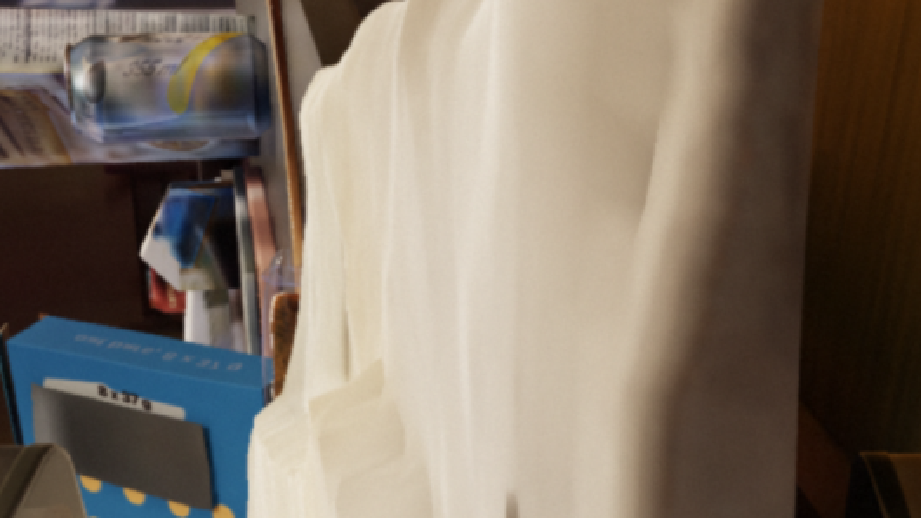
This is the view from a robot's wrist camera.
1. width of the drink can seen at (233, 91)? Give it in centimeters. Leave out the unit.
6.5
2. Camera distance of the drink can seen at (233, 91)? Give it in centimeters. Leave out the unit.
78.8
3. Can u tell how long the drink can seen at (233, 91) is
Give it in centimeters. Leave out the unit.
11.9
